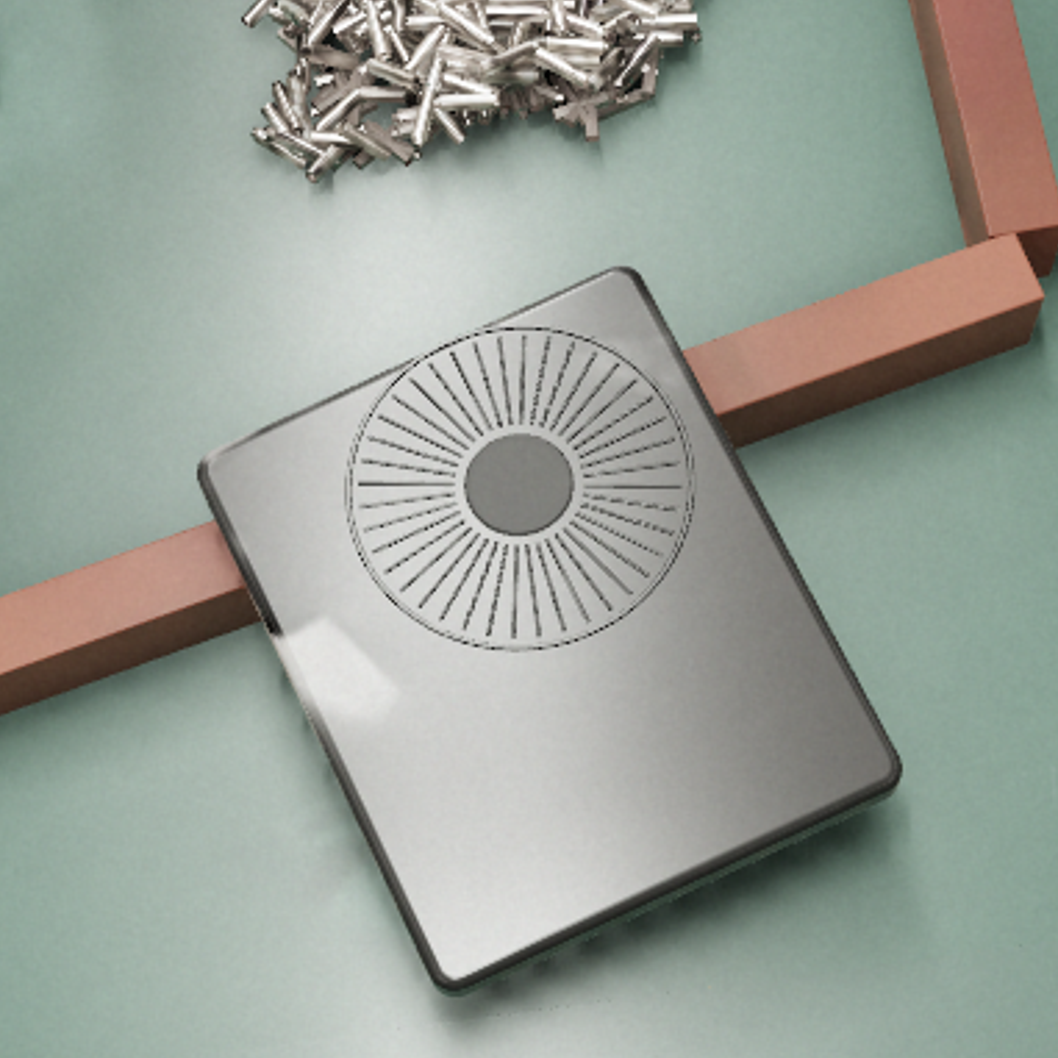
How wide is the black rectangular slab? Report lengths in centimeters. 15.3
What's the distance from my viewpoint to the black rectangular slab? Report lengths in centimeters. 87.5
